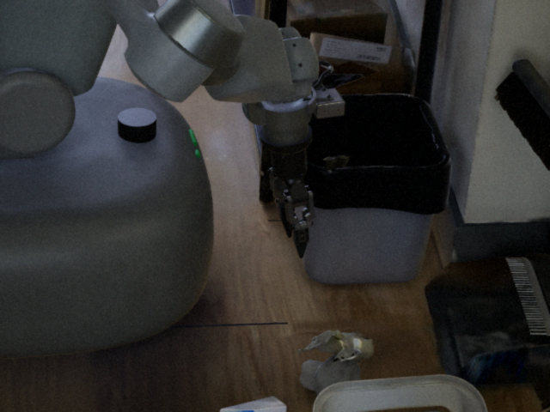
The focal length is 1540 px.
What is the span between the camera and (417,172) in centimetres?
240.8

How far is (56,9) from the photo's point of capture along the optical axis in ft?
7.083

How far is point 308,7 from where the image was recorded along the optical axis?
9.796 ft

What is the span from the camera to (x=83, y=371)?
232.2cm

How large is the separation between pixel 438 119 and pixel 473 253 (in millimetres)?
306

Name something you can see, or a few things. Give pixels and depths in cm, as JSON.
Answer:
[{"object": "small rubbish scrap", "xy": [337, 160], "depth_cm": 257.9}, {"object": "black metal shelf rack", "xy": [425, 78], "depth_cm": 263.5}, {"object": "crumpled scrap", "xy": [342, 364], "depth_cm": 224.8}]

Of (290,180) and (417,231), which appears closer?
(290,180)

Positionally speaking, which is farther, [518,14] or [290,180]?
[518,14]

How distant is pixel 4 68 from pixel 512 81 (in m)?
0.745

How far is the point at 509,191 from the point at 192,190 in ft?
1.730

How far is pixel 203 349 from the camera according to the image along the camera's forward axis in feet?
7.807

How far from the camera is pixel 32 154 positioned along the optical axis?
226.4cm

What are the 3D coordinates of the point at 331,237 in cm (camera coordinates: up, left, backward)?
(-5.0, -9.1, -247.5)

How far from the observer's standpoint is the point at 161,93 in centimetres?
169.8

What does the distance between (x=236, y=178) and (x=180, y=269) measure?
1.840 feet

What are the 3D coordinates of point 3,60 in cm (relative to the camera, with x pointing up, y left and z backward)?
(20.9, 38.9, -220.6)

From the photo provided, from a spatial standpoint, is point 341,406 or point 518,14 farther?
point 518,14

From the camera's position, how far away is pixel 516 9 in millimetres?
2301
